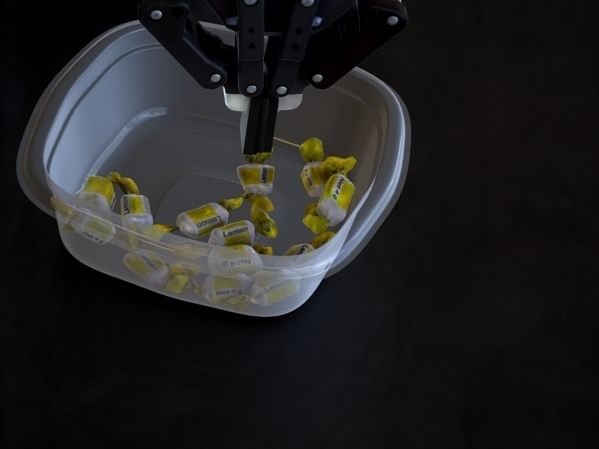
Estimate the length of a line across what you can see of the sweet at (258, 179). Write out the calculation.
Physical span ≈ 1.7 cm
Edges: (240, 181), (273, 179)
Span in the image = √((273 − 240)² + (181 − 179)²) = 33 px
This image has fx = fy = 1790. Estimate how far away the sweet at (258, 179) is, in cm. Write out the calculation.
Depth = focal length × physical span ÷ span in the image = 1790 × 1.7 ÷ 33 = 92.2 cm
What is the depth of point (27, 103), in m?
0.94
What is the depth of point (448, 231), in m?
0.91
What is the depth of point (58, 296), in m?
0.85
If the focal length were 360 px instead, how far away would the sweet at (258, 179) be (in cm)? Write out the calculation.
Depth = focal length × physical span ÷ span in the image = 360 × 1.7 ÷ 33 = 18.5 cm
